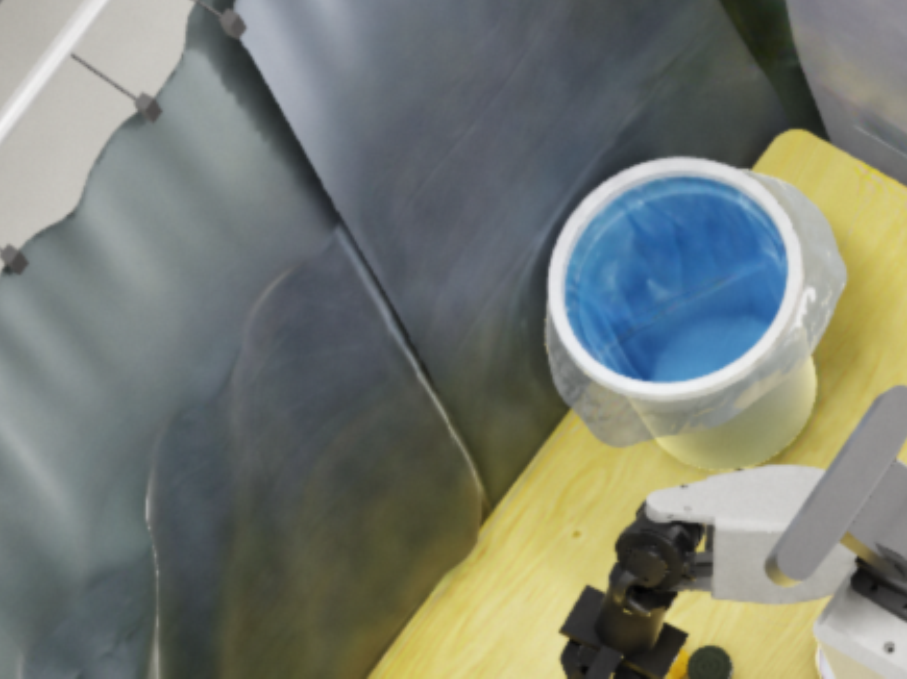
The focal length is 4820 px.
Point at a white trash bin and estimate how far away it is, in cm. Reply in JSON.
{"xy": [709, 365], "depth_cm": 460.2}
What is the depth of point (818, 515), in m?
3.603
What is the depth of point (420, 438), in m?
4.319
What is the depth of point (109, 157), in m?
3.700
